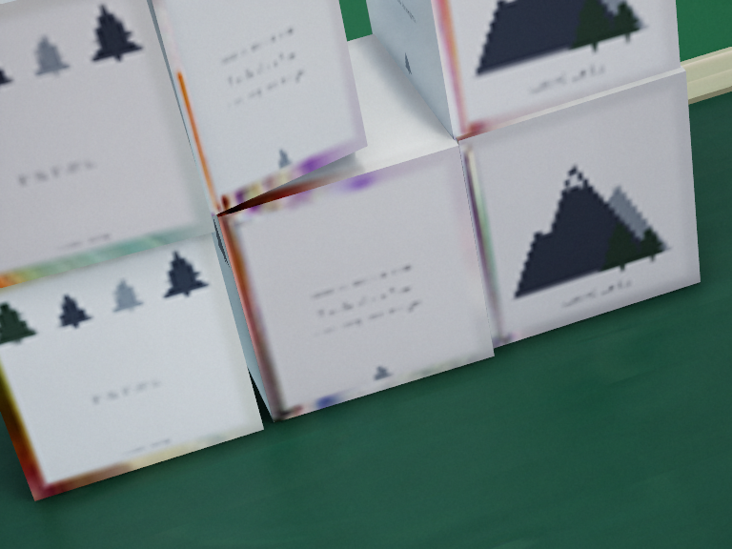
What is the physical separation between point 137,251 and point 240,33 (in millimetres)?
94

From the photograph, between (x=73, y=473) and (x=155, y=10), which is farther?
(x=73, y=473)

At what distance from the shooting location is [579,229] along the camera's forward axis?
755 mm

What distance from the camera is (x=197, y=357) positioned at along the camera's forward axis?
28.74 inches

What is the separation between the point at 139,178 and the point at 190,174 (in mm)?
19

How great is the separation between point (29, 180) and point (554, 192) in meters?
0.213

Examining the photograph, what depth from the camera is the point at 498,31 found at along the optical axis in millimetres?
692

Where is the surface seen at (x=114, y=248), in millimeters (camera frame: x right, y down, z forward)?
(-94, -10, 685)

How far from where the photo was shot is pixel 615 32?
0.708 m

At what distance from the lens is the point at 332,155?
69.4cm

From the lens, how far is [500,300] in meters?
0.765

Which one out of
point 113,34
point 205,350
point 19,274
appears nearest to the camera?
point 113,34

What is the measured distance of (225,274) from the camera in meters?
0.746

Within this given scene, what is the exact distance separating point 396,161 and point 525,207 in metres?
0.064

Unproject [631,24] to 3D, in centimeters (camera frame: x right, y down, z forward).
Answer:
(10.3, -9.7, 70.8)

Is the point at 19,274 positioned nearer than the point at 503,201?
Yes

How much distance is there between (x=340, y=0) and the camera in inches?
41.07
